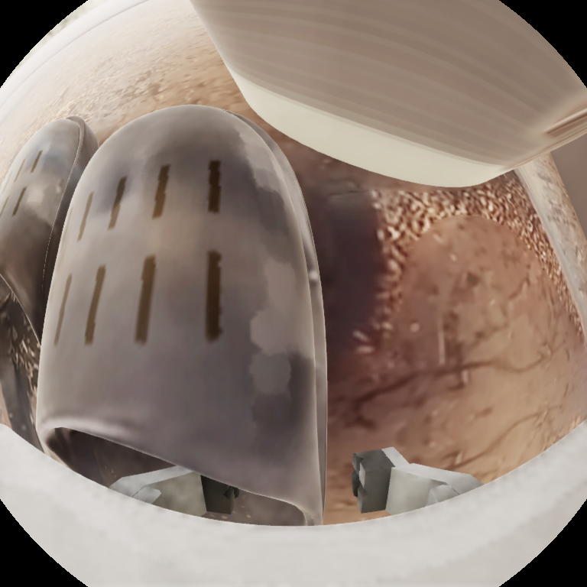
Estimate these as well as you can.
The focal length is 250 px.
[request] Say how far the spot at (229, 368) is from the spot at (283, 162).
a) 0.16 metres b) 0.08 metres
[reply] b) 0.08 metres
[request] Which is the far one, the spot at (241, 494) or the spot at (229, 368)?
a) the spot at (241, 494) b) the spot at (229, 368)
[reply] a) the spot at (241, 494)
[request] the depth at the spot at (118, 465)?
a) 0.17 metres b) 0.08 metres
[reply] b) 0.08 metres
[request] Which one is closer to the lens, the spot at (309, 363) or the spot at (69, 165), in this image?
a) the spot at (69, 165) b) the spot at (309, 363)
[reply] b) the spot at (309, 363)
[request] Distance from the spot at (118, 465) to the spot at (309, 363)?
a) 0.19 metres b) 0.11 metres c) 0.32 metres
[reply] b) 0.11 metres
